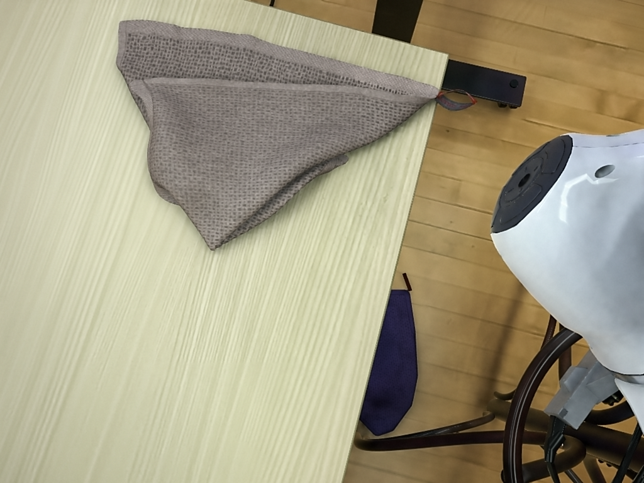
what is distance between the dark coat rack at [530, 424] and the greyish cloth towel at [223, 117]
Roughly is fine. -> about 27 inches
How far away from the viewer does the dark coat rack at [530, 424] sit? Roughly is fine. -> about 39 inches
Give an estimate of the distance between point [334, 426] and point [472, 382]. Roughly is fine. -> about 30 inches
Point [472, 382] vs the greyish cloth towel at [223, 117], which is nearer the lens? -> the greyish cloth towel at [223, 117]
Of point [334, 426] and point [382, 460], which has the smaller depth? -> point [334, 426]
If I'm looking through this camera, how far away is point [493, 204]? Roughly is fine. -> about 54 inches
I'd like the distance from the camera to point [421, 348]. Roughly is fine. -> about 52 inches
